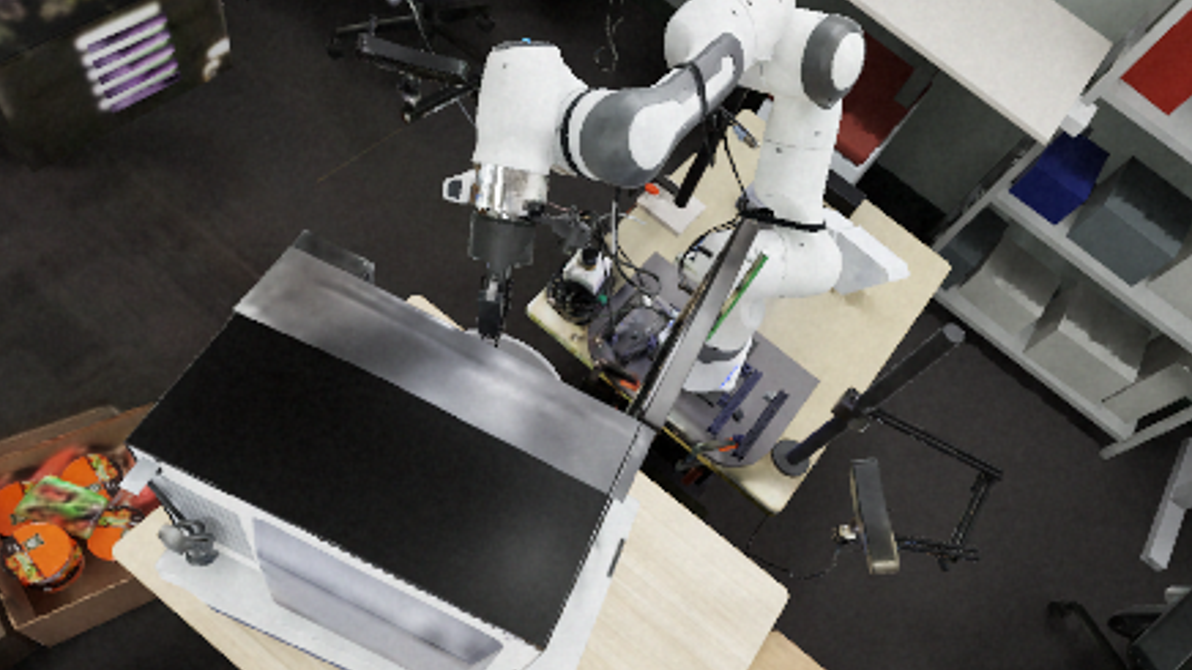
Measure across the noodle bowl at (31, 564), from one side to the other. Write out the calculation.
Actual size ~ 13.7 cm
Opposite edges: (36, 522), (36, 581)
Size in the image = 581 - 522 = 59 px
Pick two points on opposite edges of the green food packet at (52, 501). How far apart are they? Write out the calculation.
Actual size ~ 17.4 cm
Opposite edges: (27, 492), (98, 519)
Size in the image = sqrt((98 - 27)**2 + (519 - 492)**2) = 76 px
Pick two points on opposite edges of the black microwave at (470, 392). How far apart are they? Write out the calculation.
Actual size ~ 43.7 cm
Opposite edges: (265, 275), (631, 484)
Size in the image = sqrt((631 - 265)**2 + (484 - 275)**2) = 421 px
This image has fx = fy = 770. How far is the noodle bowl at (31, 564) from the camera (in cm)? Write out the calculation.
Distance from the camera = focal length * actual size / size in the image = 770 * 13.7 / 59 = 178.8 cm
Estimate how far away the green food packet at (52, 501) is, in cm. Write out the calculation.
Distance from the camera = focal length * actual size / size in the image = 770 * 17.4 / 76 = 176.3 cm
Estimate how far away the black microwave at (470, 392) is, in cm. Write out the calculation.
Distance from the camera = focal length * actual size / size in the image = 770 * 43.7 / 421 = 79.9 cm
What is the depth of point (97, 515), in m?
1.847
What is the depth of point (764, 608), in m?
1.405
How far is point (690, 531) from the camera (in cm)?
143.2
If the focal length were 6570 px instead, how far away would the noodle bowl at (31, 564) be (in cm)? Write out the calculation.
Distance from the camera = focal length * actual size / size in the image = 6570 * 13.7 / 59 = 1525.6 cm
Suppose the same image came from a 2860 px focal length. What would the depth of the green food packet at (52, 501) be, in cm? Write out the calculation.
Distance from the camera = focal length * actual size / size in the image = 2860 * 17.4 / 76 = 654.8 cm
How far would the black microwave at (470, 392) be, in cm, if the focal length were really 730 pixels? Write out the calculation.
Distance from the camera = focal length * actual size / size in the image = 730 * 43.7 / 421 = 75.8 cm
